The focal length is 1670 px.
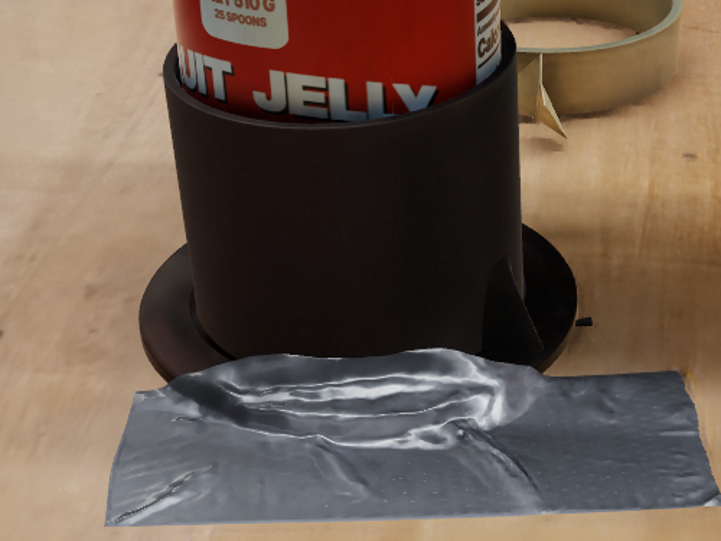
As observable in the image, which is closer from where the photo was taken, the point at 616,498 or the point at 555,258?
the point at 616,498

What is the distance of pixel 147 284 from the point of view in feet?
1.38

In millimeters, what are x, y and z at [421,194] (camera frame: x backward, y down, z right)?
(-351, -16, 13)

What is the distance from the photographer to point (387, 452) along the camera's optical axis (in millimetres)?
356

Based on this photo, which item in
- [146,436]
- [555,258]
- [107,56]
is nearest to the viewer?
[146,436]

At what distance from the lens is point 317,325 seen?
0.36m

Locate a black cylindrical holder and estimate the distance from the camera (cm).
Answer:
(315, 256), 35.5 cm

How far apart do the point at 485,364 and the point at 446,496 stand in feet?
0.13

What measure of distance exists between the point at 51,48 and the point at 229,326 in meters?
0.21

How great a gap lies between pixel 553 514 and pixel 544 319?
2.63 inches

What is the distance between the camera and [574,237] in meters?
0.43

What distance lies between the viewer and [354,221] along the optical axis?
13.80 inches

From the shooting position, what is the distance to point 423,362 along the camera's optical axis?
0.37 meters

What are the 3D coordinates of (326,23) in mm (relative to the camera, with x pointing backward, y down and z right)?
(-334, -49, -7)

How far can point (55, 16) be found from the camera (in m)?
0.58

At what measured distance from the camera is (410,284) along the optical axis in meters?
0.36

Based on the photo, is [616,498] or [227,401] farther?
[227,401]

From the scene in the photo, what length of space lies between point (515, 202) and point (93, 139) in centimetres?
16.5
